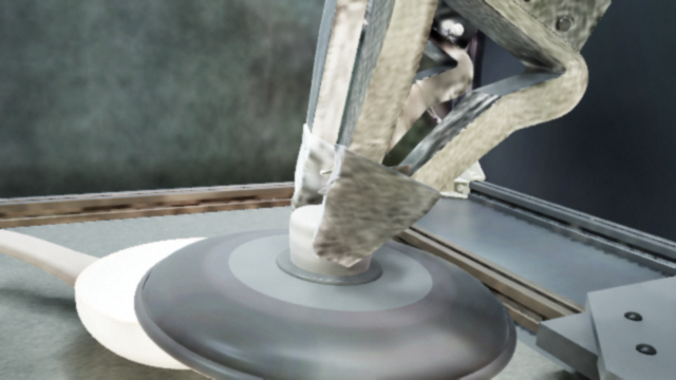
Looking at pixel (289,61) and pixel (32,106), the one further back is pixel (289,61).
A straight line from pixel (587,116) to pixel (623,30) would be 83 mm long.
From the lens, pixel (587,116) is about 530 mm away.
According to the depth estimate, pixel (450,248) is 413 mm from the camera.
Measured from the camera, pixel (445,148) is 141 mm away.
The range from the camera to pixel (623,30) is 481 mm.
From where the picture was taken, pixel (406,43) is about 126 mm away.
